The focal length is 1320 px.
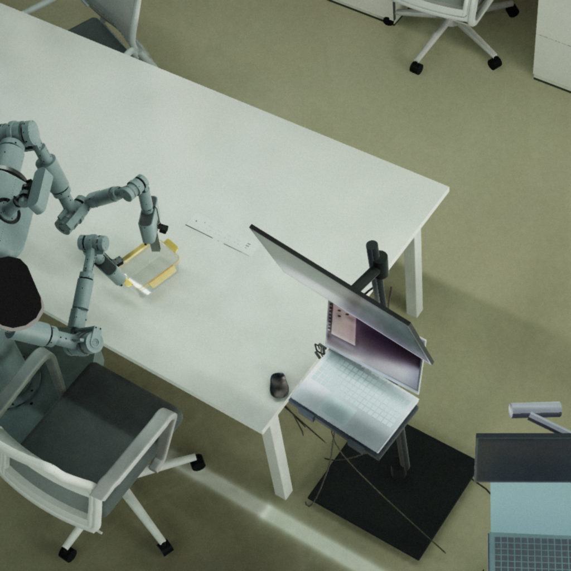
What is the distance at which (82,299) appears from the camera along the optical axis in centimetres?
423.5

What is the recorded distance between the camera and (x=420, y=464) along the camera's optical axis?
4.959 meters

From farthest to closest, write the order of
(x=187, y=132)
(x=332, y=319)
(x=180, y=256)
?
(x=187, y=132) → (x=180, y=256) → (x=332, y=319)

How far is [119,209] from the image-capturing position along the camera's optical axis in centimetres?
490.5

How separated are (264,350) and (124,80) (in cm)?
145.2

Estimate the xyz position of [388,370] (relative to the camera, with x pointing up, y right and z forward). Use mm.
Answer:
(-266, 323, 4138)

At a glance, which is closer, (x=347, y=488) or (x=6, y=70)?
(x=347, y=488)

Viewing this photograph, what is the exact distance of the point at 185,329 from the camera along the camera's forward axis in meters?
4.557

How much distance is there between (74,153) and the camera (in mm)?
5095

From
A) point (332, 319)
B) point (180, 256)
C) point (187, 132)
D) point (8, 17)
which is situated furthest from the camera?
point (8, 17)

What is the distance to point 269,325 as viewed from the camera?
453.4cm

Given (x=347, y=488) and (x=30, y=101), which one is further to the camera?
(x=30, y=101)

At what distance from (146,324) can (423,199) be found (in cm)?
109.8

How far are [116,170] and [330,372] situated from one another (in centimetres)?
133.0

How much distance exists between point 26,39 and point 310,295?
181.5 cm

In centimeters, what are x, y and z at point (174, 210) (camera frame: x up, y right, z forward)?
(27.6, -41.0, 487.8)

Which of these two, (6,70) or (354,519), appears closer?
(354,519)

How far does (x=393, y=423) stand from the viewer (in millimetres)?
4101

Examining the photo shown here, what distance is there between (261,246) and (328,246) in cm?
24.0

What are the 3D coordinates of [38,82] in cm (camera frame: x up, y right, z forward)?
(81.8, -99.8, 534.4)

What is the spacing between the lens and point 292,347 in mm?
4471

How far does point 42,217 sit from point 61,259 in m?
0.223

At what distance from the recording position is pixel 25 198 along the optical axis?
4038 mm
